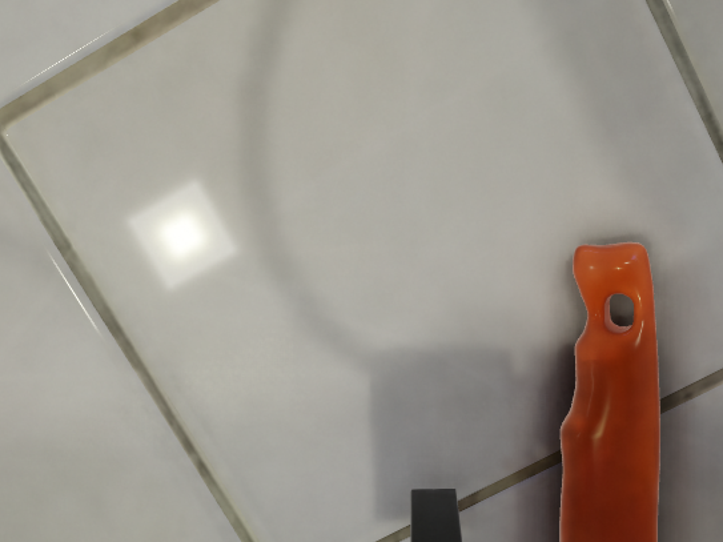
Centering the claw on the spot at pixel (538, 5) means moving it 0.5 inches to the left and 3.4 inches up.
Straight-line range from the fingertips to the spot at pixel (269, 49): 4.0 inches.
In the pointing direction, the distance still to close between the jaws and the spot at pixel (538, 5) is 0.8 inches.
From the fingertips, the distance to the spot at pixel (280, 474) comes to 2.5 inches.
